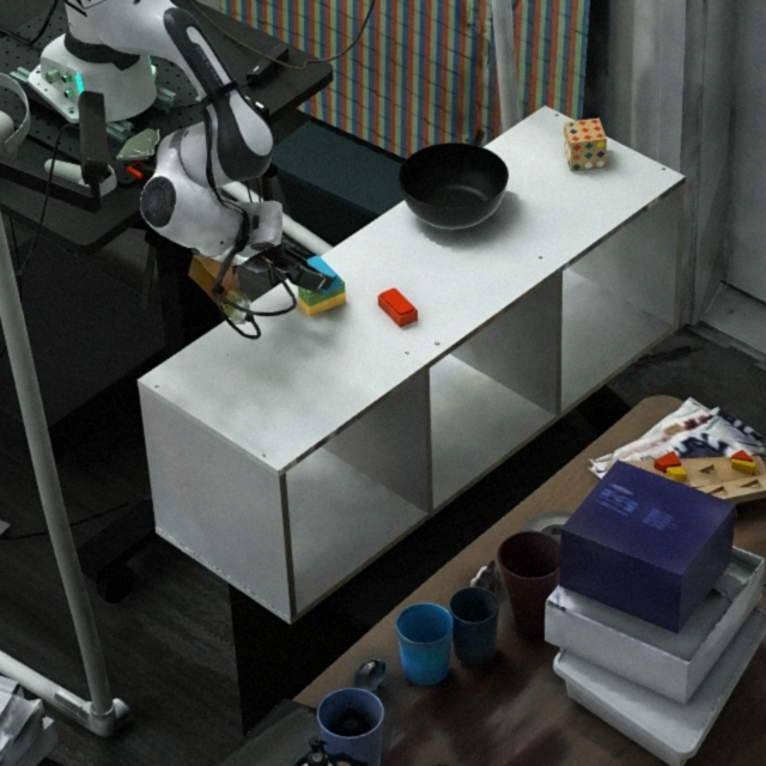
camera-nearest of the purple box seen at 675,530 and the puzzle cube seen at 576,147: purple box
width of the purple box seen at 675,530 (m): 0.22
